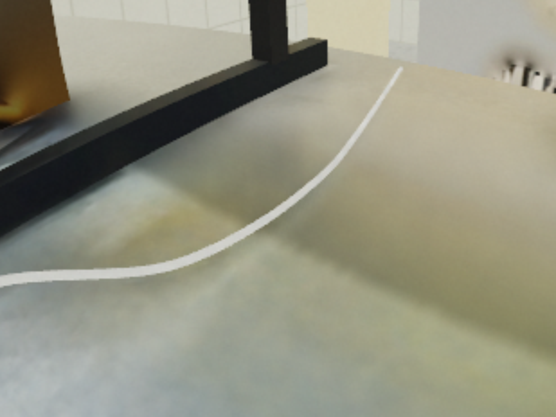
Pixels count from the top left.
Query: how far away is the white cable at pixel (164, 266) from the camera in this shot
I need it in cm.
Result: 20.2 cm
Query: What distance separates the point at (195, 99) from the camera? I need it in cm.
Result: 33.9 cm
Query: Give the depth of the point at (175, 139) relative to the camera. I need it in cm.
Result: 33.7 cm
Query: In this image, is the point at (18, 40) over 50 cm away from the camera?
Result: No
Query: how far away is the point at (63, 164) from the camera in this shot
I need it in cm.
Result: 26.8 cm
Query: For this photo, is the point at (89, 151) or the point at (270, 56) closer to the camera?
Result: The point at (89, 151)
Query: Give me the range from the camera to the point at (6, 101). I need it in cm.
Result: 37.5 cm
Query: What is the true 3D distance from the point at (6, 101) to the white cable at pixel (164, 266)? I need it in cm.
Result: 30.5 cm
